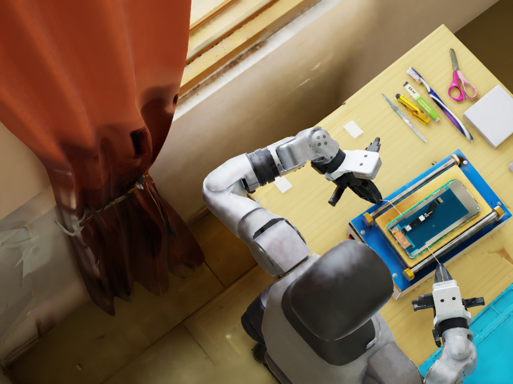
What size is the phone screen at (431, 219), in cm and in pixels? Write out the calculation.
Actual size: about 16.7 cm
Edge pixels: (397, 243), (470, 193)
Size in pixels = sqrt((470 - 397)^2 + (243 - 193)^2) = 88 px
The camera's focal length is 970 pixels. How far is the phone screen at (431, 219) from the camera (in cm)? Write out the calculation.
Depth = focal length * actual size / size in pixels = 970 * 16.7 / 88 = 184.1 cm
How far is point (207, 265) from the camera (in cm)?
262.6
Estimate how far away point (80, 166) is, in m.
1.70
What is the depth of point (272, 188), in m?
1.90
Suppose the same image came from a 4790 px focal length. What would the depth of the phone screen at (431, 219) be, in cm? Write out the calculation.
Depth = focal length * actual size / size in pixels = 4790 * 16.7 / 88 = 909.0 cm
